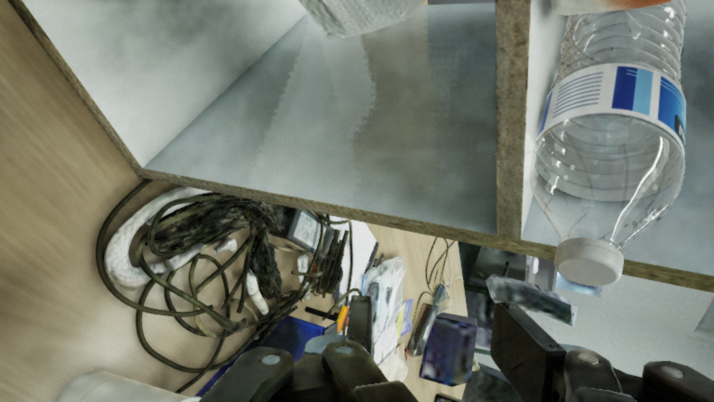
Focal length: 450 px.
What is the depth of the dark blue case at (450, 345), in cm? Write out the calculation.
Real span ~ 20.5 cm
Endpoints: (443, 384), (456, 314)
Span in pixels = sqrt((456 - 443)**2 + (384 - 314)**2) = 71 px
Depth = focal length * real span / span in pixels = 450 * 20.5 / 71 = 129.9 cm
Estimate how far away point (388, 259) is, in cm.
94.9
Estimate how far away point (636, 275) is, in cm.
22.5
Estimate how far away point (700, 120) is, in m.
0.276
